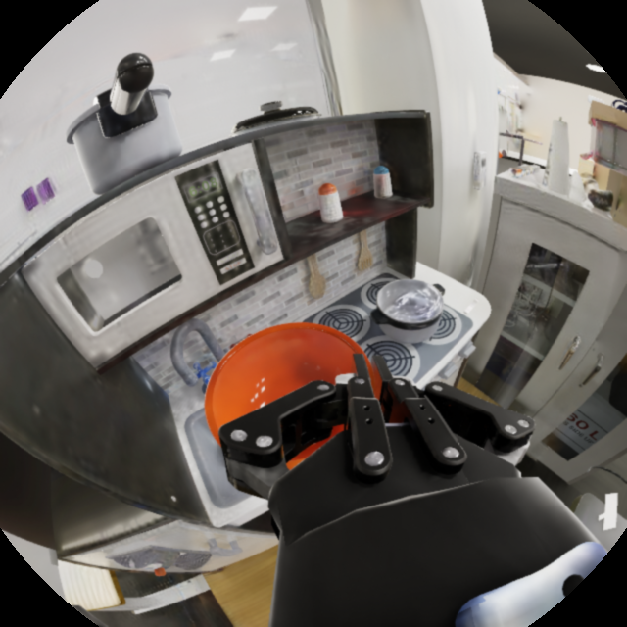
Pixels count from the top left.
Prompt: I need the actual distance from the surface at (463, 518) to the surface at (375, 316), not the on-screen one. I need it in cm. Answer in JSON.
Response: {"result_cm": 41.7}

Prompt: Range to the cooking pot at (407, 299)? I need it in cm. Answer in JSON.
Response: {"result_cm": 51.6}

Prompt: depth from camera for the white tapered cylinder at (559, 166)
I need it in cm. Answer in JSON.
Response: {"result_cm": 37.5}

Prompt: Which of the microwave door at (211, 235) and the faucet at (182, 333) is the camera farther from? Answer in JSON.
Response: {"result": "faucet"}

